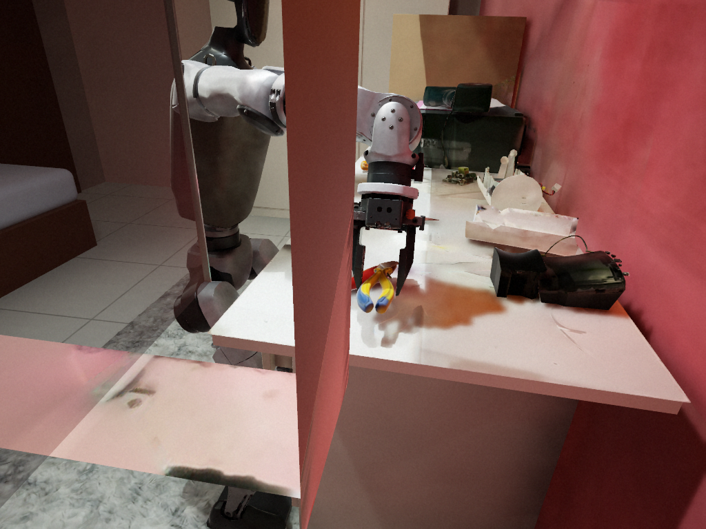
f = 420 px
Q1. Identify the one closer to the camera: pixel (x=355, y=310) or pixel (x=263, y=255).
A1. pixel (x=355, y=310)

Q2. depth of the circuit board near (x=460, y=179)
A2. 41.1 in

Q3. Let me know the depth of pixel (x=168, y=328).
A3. 74.6 in

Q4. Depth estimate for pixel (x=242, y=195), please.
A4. 32.8 in

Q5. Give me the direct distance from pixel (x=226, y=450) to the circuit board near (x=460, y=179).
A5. 34.9 in

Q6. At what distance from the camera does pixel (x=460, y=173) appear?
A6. 42.0 in

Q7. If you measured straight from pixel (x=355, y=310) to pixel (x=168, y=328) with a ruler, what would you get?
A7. 64.1 in

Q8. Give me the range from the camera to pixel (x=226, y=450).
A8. 12.2 in

